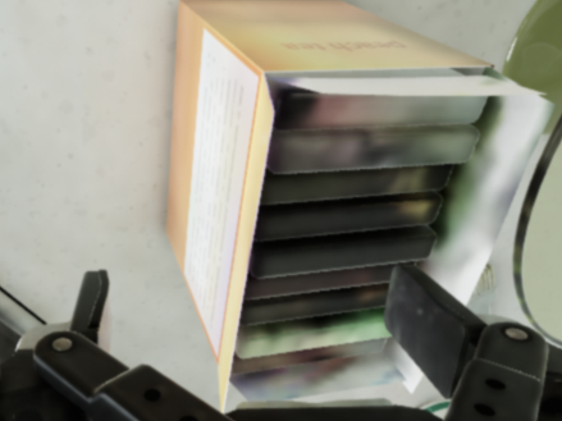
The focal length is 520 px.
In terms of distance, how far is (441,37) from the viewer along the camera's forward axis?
0.317 metres

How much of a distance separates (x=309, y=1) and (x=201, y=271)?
0.142m

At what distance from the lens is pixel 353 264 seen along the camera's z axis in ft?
0.674

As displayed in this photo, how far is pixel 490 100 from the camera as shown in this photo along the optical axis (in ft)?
0.643

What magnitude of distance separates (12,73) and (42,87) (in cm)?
1.5

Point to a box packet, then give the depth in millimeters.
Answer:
(292,159), 167 millimeters

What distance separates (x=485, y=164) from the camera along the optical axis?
0.200m

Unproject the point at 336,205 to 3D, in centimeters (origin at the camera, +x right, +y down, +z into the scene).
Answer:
(1.7, -0.1, 19.3)

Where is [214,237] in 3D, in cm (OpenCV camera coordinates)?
(-3.1, 1.2, 22.0)

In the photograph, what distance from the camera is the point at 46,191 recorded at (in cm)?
26.3

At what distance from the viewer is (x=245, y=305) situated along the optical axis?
0.203m

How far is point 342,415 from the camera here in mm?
96

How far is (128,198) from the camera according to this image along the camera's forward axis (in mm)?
288
